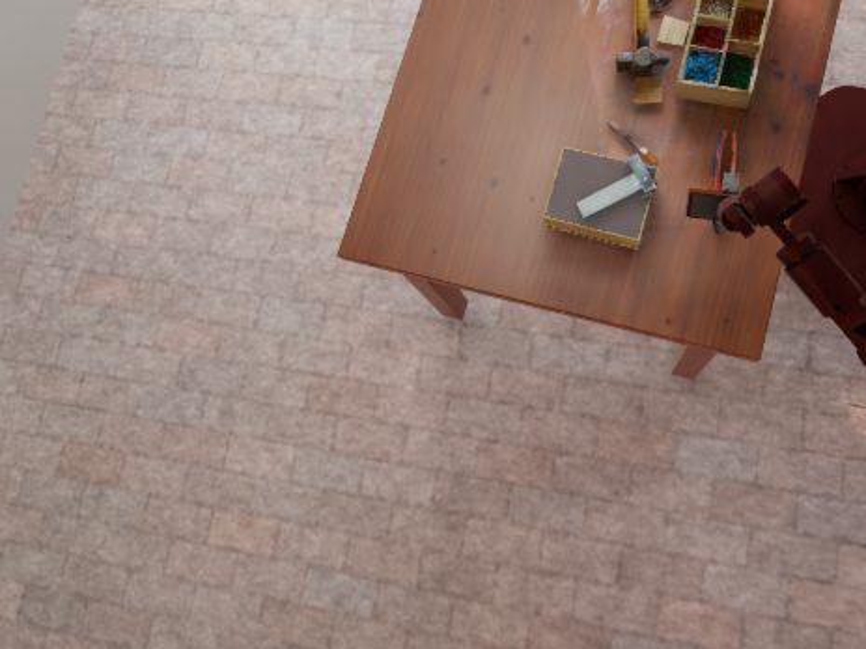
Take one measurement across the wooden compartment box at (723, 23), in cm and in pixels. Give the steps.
Actual size ≈ 15.2 cm
Opposite edges: (692, 16), (765, 33)
Apparent size = √((765 − 692)² + (33 − 16)²) = 75 px
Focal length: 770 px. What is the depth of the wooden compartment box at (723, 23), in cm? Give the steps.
Depth = focal length × actual size / apparent size = 770 × 15.2 / 75 = 156.1 cm
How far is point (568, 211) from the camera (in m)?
1.482
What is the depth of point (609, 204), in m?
1.466
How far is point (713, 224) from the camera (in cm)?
147.8
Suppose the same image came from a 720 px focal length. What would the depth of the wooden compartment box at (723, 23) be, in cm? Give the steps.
Depth = focal length × actual size / apparent size = 720 × 15.2 / 75 = 145.9 cm
